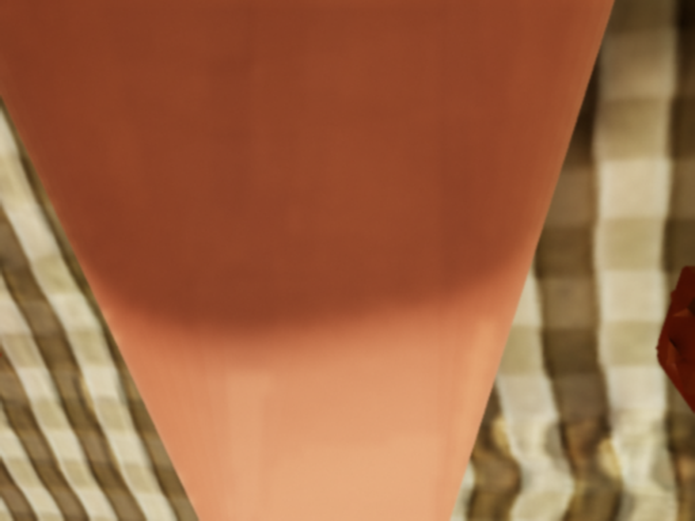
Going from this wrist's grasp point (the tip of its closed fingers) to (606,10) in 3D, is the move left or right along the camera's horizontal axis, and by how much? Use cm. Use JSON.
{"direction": "right", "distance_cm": 2.4}

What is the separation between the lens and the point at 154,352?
0.060 m

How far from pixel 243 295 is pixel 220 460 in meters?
0.026

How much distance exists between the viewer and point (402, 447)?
74mm

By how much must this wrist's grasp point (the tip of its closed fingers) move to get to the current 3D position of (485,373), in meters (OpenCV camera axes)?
(0.018, 0.007, 0.004)

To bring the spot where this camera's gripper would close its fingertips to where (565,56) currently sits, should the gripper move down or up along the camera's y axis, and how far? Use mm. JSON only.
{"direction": "up", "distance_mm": 21}

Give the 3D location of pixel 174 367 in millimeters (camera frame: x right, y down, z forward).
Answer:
(-17, 10, 60)

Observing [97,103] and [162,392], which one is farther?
[162,392]

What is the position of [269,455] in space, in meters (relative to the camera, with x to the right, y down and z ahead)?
(-0.008, 0.021, 0.068)

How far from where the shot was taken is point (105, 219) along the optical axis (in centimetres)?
5.1

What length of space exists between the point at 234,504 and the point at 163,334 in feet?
0.092

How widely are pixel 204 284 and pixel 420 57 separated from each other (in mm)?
25

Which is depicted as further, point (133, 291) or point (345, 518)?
point (345, 518)

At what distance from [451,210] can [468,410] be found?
0.032m

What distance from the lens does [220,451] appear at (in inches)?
2.66

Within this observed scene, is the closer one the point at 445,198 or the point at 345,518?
the point at 445,198

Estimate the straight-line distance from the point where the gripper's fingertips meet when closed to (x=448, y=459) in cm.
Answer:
2.7

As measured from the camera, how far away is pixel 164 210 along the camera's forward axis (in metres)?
0.048

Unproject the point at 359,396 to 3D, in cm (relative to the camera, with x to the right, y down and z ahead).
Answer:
(0.1, 1.4, 6.5)

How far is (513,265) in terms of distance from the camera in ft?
0.203

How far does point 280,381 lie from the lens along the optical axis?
0.198ft

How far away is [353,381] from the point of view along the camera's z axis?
0.207 feet

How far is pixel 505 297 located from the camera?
0.213 ft

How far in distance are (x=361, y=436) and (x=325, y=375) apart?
0.013 meters
